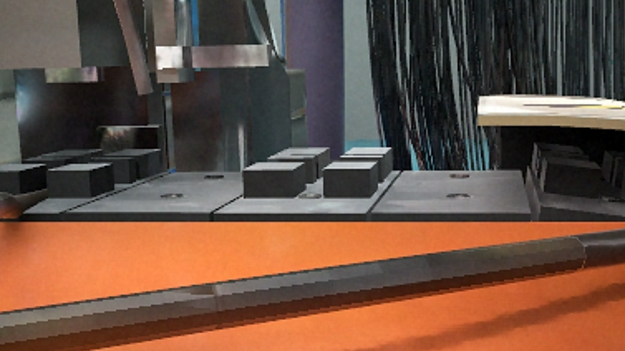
Input: Quick one: the dark fixture near x=290, y=194 nearer the lens than the hanging black cable bundles near x=524, y=38?
A: No
B: Yes
Output: B
Input: checking depth order, the surface at x=135, y=72 or the surface at x=322, y=43 nearer the camera?
A: the surface at x=135, y=72
B: the surface at x=322, y=43
Output: A
Input: Verify: the surface at x=456, y=265 has smaller depth from the camera than the surface at x=96, y=154.
A: Yes
B: No
Output: A
Input: How far does the surface at x=32, y=72 lie from the point of view of this shot?
A: 0.077 m
B: 0.242 m
C: 0.137 m
Output: B
Input: Which object has the greater depth, the surface at x=319, y=300 or the surface at x=498, y=237?
A: the surface at x=319, y=300
B: the surface at x=498, y=237
Output: B
